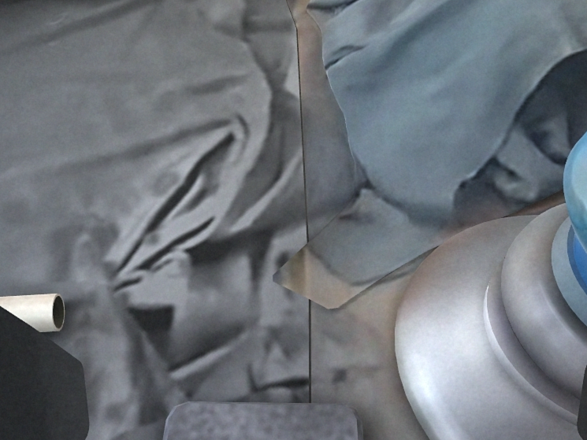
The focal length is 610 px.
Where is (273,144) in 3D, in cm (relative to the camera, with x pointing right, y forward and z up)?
(-0.9, 27.9, 3.5)

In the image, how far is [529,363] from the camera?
0.18 meters

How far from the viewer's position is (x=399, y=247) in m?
0.24

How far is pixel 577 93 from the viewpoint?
0.801 feet

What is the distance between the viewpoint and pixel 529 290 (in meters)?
0.18

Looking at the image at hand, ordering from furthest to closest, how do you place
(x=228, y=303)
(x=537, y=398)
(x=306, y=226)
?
(x=306, y=226), (x=228, y=303), (x=537, y=398)

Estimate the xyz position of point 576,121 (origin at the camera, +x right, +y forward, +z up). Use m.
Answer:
(0.118, 0.253, 0.041)

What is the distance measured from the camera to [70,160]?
0.892 ft

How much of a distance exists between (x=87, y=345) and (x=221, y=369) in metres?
0.05

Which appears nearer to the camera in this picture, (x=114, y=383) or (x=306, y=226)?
(x=114, y=383)

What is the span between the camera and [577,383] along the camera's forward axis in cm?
16.8

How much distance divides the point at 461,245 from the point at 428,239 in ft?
0.06

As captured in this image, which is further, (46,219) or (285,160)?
(285,160)

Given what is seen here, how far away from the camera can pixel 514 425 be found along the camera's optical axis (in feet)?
0.57

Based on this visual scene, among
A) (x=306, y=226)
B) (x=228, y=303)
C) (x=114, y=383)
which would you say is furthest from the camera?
(x=306, y=226)

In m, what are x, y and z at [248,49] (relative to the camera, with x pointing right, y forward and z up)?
(-0.025, 0.333, 0.093)

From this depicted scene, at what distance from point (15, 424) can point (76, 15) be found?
1.113 feet

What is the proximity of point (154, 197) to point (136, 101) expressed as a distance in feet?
0.23

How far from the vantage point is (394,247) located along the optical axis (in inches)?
9.32

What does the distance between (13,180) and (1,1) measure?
0.555 ft

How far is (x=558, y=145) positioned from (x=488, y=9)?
0.07 m

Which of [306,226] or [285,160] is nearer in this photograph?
[306,226]

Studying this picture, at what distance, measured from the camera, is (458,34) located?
270 mm
